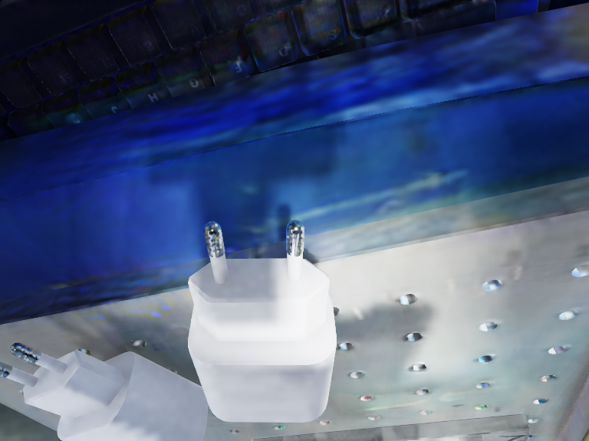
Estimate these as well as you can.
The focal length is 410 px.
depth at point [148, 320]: 6 inches.
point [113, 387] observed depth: 5 inches.
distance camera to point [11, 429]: 9 inches.
